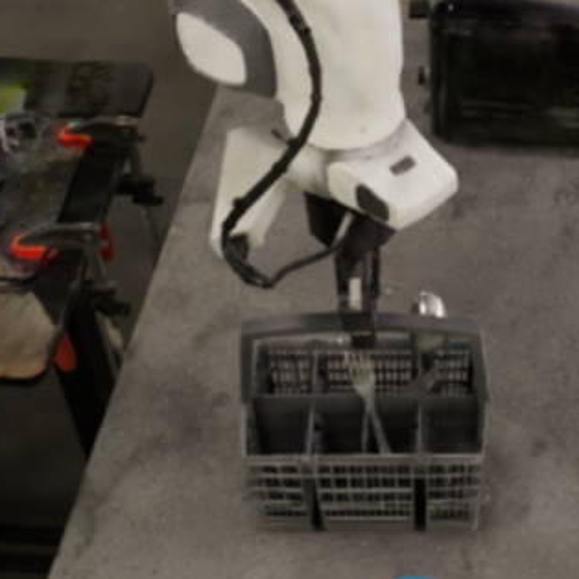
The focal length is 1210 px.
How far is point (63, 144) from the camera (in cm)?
153.7
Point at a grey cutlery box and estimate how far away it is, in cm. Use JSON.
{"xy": [334, 437], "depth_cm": 116.6}
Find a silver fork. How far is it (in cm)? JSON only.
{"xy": [364, 388], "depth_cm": 111.0}
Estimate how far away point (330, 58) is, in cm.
80.3
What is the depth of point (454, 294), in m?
1.39
